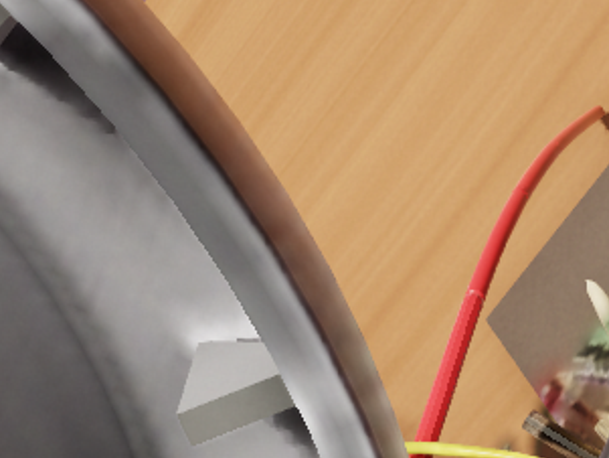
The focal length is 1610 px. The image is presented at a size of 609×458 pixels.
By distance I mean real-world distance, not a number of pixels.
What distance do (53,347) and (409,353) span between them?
0.387 m

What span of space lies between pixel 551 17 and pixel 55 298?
0.385 m

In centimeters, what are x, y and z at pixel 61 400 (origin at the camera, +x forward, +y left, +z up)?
(7.3, 1.1, -0.8)

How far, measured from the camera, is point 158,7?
0.583m

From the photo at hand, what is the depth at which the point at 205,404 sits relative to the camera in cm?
6.3

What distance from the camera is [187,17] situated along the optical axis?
0.569 meters

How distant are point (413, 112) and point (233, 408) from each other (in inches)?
16.41

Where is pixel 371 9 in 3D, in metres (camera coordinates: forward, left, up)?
(0.500, -0.021, 0.068)

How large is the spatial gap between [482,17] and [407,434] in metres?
0.121

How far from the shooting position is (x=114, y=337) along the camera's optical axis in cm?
7.4

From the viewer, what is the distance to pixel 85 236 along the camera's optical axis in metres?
0.072

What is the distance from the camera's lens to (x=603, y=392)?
0.399 m

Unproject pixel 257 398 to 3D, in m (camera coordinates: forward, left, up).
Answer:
(0.063, 0.002, -0.007)

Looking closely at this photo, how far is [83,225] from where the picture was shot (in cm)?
7.2

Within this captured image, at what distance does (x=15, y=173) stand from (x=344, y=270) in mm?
413

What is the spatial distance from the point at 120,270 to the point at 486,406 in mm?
368

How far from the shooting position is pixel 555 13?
1.457 ft

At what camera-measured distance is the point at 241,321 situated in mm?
69
